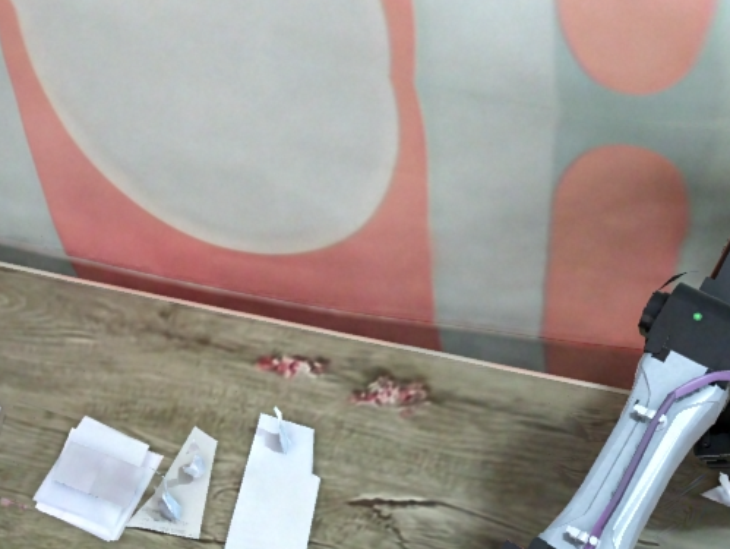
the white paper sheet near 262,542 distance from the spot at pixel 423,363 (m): 0.23
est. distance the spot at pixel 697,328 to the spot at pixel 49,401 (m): 0.69
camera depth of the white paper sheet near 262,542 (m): 1.45
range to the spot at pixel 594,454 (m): 1.46
